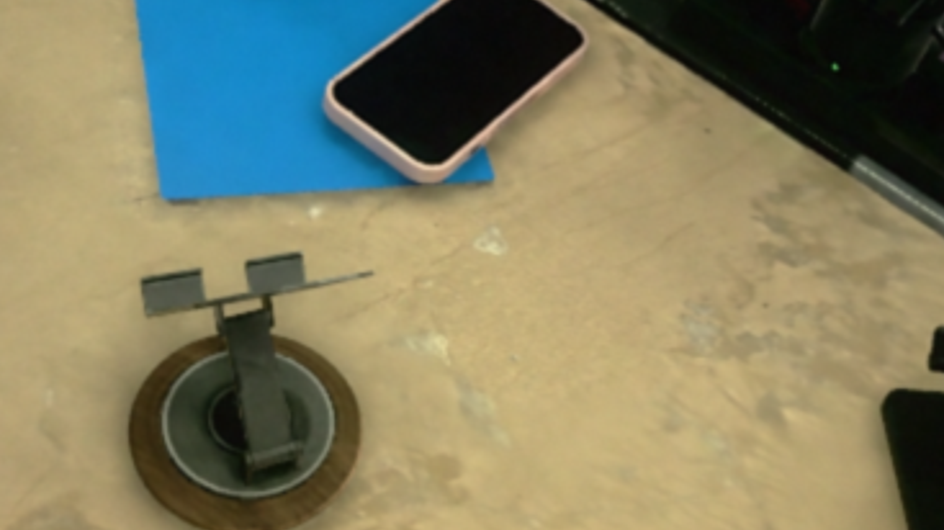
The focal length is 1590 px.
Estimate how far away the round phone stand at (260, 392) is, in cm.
65.7
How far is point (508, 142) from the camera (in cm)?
81.2
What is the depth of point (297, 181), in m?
0.756
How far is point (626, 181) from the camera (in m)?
0.815
